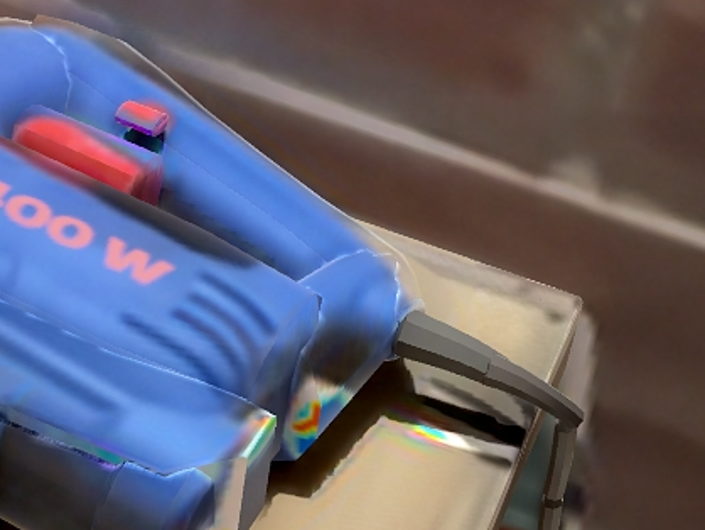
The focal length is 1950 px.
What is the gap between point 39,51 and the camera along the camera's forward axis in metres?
0.622

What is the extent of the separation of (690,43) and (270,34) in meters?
0.137

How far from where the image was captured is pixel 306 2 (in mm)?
615

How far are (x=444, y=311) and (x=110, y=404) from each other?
156mm

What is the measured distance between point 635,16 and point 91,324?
0.607 feet

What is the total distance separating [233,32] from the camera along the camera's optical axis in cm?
63.3

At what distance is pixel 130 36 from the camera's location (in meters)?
0.650

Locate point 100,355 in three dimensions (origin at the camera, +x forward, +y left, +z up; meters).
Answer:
(0.516, 0.067, -0.024)

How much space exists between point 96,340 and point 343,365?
71 mm

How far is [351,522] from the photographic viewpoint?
54.9cm

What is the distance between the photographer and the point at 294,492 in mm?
555

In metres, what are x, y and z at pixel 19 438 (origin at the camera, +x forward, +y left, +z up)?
(0.498, 0.086, -0.045)

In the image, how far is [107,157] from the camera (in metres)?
0.592

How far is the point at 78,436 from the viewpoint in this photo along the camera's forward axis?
1.615 feet

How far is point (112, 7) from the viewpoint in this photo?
2.119 feet

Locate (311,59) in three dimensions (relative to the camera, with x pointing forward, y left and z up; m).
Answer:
(0.628, 0.013, 0.066)

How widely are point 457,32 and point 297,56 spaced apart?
0.058 meters
